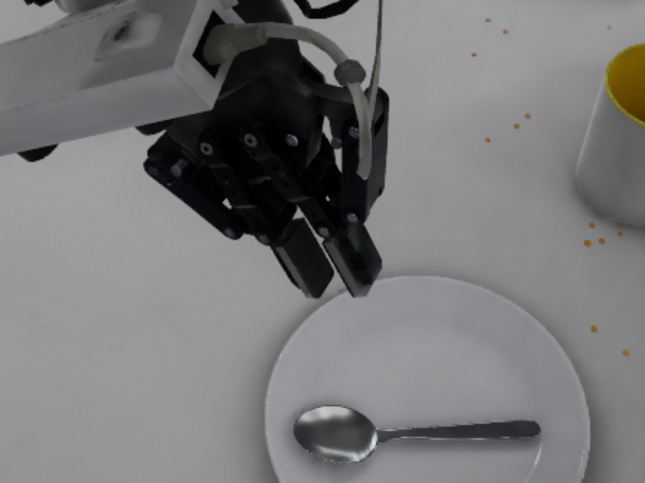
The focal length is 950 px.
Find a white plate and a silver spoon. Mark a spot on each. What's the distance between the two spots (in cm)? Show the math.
White plate: pixel (454, 347), depth ≈ 59.4 cm
Silver spoon: pixel (340, 443), depth ≈ 54.9 cm
Gap across the image ≈ 8.7 cm
Depth gap = 59.4 − 54.9 = 4.5 cm
Straight-line distance = √(gap across the image² + depth gap²) = √(8.7² + 4.5²) = 9.8 cm
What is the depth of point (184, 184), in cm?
45.0
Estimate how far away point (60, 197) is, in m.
0.66
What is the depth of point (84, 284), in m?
0.62
